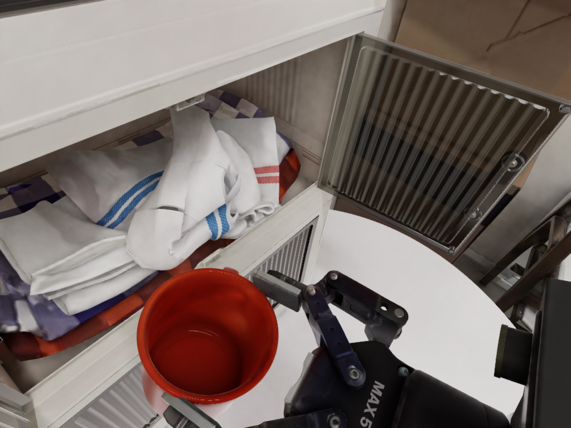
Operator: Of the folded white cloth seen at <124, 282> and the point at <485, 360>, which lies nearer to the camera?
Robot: The folded white cloth seen at <124, 282>.
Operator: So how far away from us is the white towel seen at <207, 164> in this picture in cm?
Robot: 33.5 cm.
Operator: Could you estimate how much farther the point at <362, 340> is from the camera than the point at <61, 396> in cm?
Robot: 36.4 cm.
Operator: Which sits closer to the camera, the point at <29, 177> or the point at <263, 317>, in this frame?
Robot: The point at <263, 317>.
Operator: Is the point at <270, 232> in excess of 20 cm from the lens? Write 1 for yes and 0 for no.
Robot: 1
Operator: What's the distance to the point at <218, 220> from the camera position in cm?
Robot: 35.4 cm.
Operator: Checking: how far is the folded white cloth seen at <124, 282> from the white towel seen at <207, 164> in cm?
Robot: 14.3 cm.
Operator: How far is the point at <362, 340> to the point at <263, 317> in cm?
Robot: 47.4 cm.
